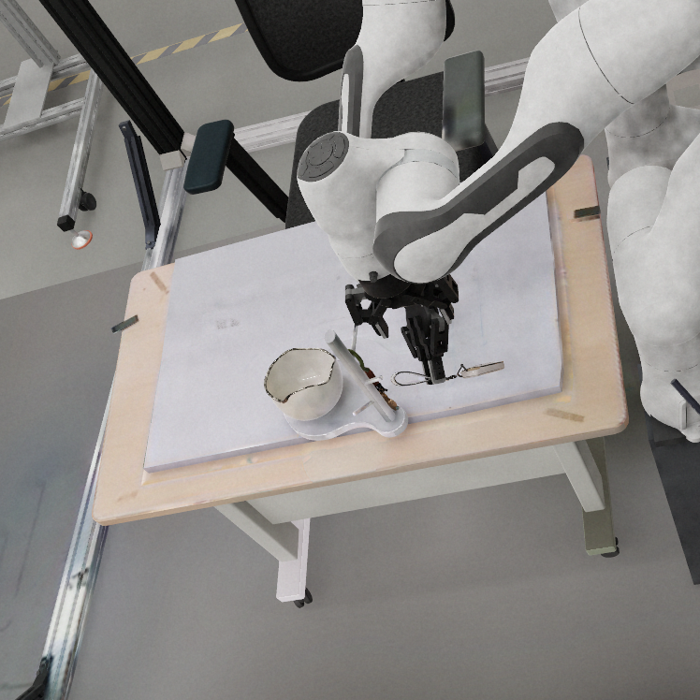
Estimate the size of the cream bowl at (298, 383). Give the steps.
Actual size ~ 13.3 cm
Edges: (279, 408), (333, 354)
Size in the image = sqrt((333 - 279)**2 + (408 - 354)**2) = 76 px
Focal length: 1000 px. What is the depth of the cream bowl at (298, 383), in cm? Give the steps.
Depth = focal length * actual size / size in the image = 1000 * 13.3 / 76 = 175.0 cm
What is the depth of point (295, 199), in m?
2.363
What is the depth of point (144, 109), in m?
3.083
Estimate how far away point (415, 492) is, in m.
2.083
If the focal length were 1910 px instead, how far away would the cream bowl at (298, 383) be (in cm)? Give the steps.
Depth = focal length * actual size / size in the image = 1910 * 13.3 / 76 = 334.2 cm
